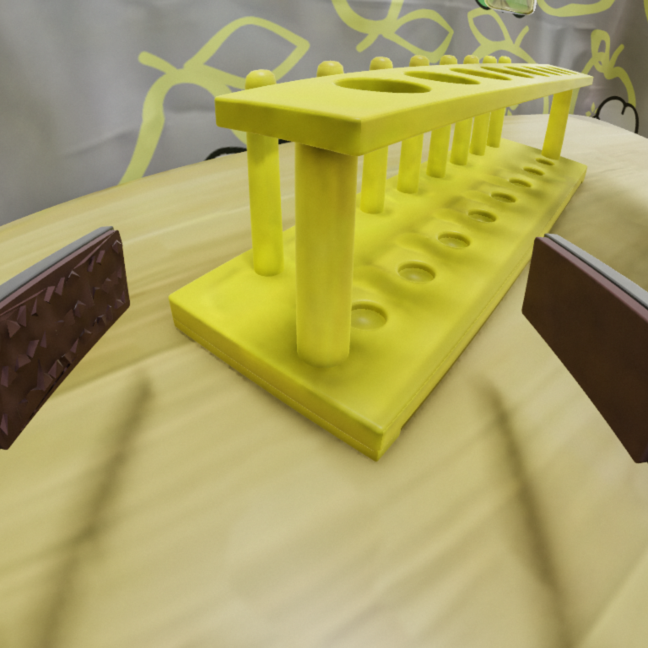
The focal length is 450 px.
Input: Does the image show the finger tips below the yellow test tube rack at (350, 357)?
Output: no
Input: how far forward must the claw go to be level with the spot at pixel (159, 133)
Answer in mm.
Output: 193 mm
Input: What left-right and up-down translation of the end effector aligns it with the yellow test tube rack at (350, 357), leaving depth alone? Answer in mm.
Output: 6 mm right; 28 mm down
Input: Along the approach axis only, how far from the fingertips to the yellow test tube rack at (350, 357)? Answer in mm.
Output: 8 mm
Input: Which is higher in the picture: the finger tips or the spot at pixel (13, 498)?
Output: the finger tips
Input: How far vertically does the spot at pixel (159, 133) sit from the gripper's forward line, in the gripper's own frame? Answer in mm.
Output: 28 mm up
